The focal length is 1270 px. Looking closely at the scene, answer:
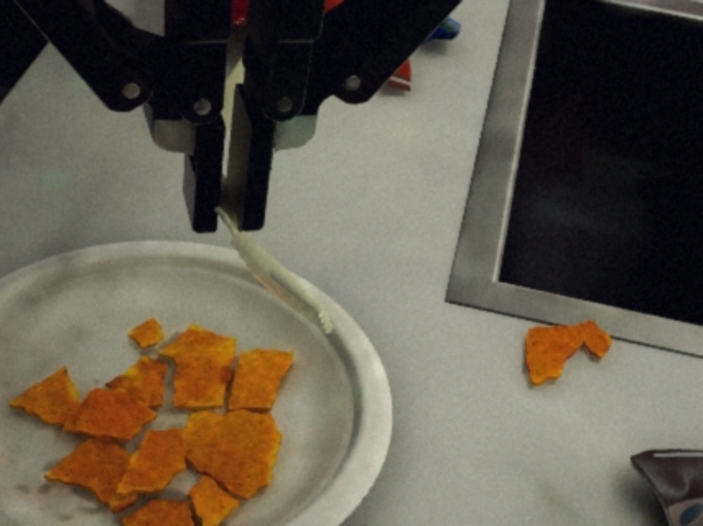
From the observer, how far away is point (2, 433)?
0.399 m

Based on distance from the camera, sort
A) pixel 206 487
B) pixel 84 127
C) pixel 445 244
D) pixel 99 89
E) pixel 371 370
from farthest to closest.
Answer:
pixel 84 127 → pixel 445 244 → pixel 371 370 → pixel 206 487 → pixel 99 89

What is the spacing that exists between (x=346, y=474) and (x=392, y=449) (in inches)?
1.39

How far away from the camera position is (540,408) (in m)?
0.440

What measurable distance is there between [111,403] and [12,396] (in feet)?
0.107

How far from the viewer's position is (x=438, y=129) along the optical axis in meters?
0.567

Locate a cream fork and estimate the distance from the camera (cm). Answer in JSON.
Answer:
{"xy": [264, 272], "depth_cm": 32.8}

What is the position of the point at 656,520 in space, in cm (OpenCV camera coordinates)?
(9.8, 8.3, 40.7)

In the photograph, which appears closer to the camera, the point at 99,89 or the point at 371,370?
the point at 99,89

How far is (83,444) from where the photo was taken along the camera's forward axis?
1.306 ft

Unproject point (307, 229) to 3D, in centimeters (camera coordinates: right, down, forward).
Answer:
(-1.8, -1.3, 50.1)

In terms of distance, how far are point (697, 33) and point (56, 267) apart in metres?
0.396

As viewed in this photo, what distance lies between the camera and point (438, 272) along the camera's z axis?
490 millimetres

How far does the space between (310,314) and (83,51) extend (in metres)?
0.086

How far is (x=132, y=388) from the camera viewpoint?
0.418 metres

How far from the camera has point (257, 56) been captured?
342 mm

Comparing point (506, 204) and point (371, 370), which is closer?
point (371, 370)

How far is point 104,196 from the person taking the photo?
0.503 m
